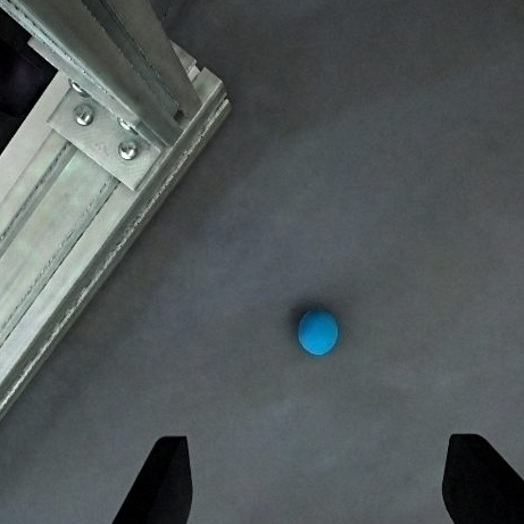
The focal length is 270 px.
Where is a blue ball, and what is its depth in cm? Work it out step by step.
Location: (323, 331)
Opposite edges: (303, 317), (332, 346)
Size in the image = sqrt((332 - 303)^2 + (346 - 317)^2) = 41 px
Physical size: about 3.2 cm
Distance = focal length * physical size / size in the image = 270 * 3.2 / 41 = 21.1 cm
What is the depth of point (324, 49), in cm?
22.4
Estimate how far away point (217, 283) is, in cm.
24.1
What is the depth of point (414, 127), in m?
0.226
